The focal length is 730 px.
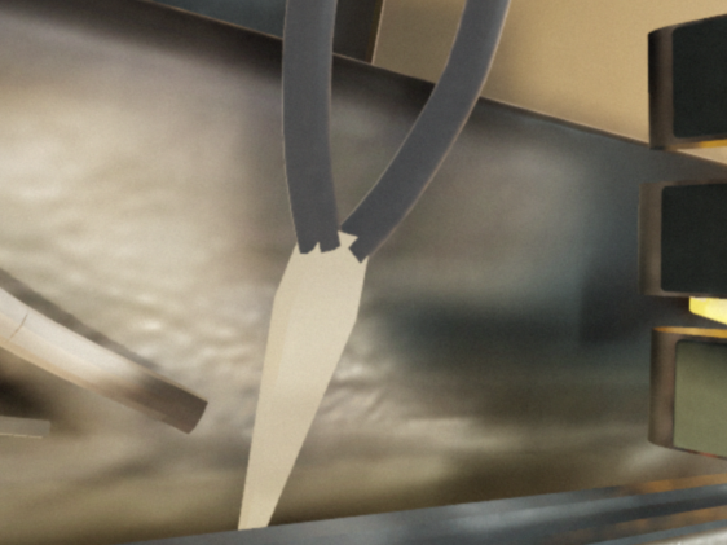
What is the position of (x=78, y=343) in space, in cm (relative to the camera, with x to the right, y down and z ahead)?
(-5.0, 1.2, 12.8)

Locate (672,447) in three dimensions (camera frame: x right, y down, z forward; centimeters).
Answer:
(6.4, 3.6, 15.1)

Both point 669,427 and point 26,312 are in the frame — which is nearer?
point 26,312

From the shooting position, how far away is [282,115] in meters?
0.144

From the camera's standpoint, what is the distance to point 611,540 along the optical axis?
0.130 m

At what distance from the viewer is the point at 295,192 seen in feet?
0.473

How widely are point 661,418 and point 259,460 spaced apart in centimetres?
8.5

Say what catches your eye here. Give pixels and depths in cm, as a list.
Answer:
- grey handled pliers [298, 392]: 15.2 cm
- curved beige strip [61, 350]: 12.6 cm

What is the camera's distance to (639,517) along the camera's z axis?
15.6cm

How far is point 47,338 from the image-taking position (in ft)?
0.406

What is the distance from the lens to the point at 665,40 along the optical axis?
0.149 metres

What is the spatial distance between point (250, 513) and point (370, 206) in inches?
2.71

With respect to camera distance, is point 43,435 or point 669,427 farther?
point 669,427

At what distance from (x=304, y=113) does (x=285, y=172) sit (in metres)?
0.014

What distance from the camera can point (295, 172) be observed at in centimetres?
14.3

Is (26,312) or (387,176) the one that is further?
(387,176)

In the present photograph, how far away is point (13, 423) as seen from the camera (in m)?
0.128

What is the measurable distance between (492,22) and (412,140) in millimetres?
31
